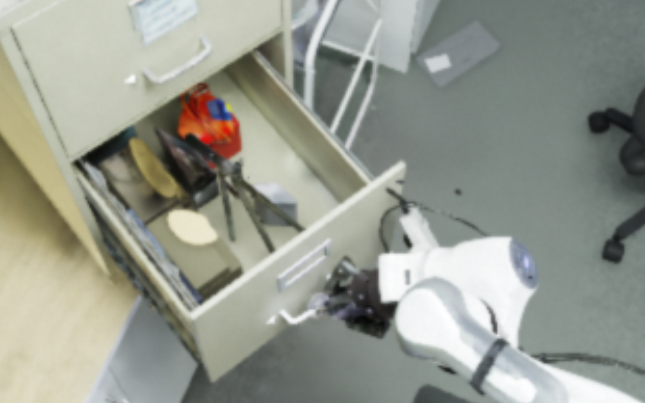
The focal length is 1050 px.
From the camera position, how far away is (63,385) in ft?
5.654

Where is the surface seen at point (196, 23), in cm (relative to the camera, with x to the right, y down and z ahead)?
(-16.0, -22.7, 134.2)

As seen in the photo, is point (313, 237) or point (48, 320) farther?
point (48, 320)

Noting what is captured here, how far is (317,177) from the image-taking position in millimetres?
1726

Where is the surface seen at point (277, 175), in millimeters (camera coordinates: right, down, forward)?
(-73, -43, 1730)

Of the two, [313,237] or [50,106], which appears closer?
[50,106]

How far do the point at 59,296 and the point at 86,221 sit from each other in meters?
0.279

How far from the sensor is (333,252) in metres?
1.497

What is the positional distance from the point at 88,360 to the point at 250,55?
56.3cm

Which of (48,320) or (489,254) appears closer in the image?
(489,254)

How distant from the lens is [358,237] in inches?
59.99

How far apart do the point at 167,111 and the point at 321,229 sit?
0.509 meters

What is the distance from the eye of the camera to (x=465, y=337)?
47.43 inches

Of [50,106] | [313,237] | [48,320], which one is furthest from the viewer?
[48,320]

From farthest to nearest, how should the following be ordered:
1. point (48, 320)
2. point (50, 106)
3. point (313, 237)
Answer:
point (48, 320)
point (313, 237)
point (50, 106)

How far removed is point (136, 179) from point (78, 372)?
0.359 metres

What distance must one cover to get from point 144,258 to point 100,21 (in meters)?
0.396

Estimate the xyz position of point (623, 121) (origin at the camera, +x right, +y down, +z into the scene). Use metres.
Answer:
(0.841, -0.223, 2.868)

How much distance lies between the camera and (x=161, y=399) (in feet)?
7.587

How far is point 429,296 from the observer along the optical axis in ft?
4.086

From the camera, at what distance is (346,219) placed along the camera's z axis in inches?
55.87

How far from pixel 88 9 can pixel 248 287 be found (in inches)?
16.19

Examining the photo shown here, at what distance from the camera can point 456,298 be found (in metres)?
1.237
